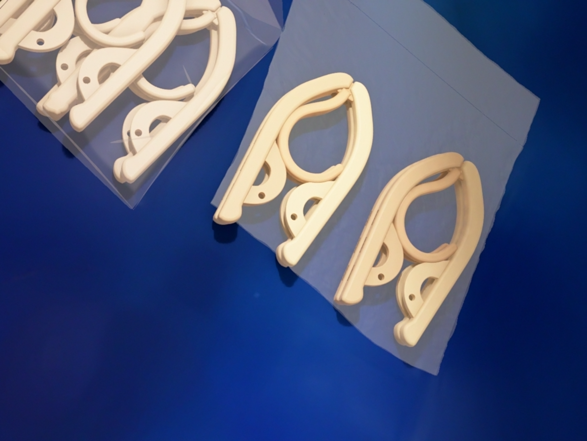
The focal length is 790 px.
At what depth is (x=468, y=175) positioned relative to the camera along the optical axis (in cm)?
52.3

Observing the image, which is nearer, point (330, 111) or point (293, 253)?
point (293, 253)

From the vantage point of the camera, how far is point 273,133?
49.1 cm

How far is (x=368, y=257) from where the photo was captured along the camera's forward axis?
19.34 inches

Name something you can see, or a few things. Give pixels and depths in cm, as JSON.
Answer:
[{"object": "beige folding hanger", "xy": [255, 161], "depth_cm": 48.4}]

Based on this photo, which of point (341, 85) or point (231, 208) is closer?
point (231, 208)

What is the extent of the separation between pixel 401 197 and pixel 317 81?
92 mm

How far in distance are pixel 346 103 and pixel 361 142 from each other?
0.108 ft

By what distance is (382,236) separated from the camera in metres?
0.497

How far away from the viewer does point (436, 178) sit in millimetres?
528

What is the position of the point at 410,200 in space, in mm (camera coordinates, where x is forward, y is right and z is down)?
(509, 75, -13)

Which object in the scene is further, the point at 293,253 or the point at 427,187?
the point at 427,187

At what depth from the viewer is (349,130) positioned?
52.0cm

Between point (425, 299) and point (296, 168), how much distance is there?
11.6cm

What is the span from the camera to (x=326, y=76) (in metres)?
0.509

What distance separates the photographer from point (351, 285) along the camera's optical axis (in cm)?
48.4

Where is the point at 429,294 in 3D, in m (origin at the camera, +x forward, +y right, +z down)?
(0.499, 0.086, 0.047)

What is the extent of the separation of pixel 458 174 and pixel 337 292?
115mm
